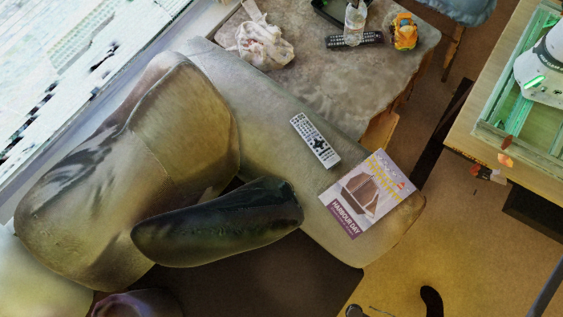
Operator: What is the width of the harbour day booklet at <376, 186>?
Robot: 15.3 cm.
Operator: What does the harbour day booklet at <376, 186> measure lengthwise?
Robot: 23.0 cm.
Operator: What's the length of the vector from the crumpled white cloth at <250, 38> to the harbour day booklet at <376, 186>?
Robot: 66.0 cm.
